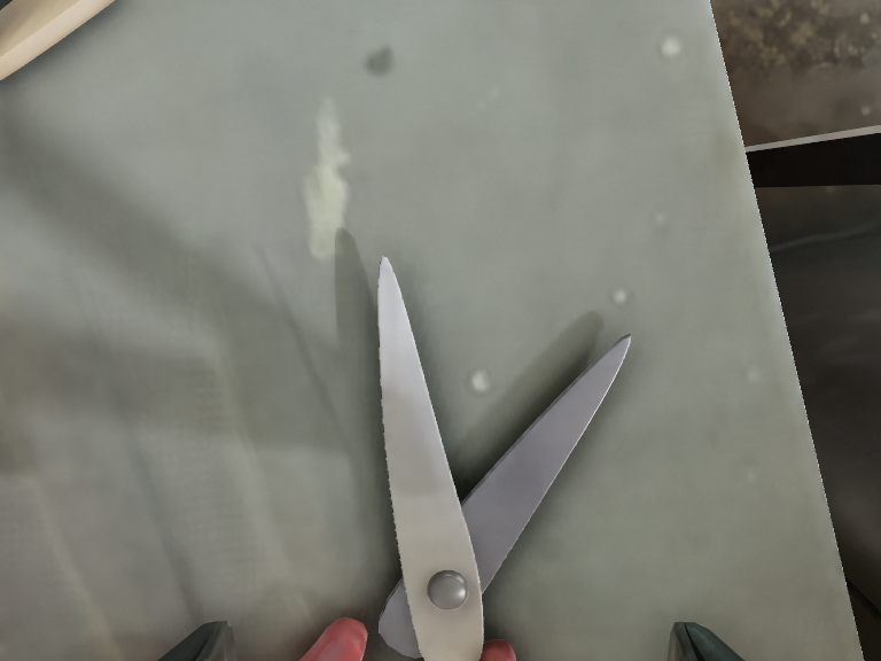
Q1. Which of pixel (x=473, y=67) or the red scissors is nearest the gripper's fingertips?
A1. The red scissors.

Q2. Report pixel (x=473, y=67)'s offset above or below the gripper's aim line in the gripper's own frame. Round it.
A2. 0.07m up.

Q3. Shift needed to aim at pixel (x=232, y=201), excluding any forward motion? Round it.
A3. 0.03m to the left, 0.05m up.

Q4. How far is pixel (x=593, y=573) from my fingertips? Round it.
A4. 0.04m.

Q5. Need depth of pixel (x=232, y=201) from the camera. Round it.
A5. 0.11m.

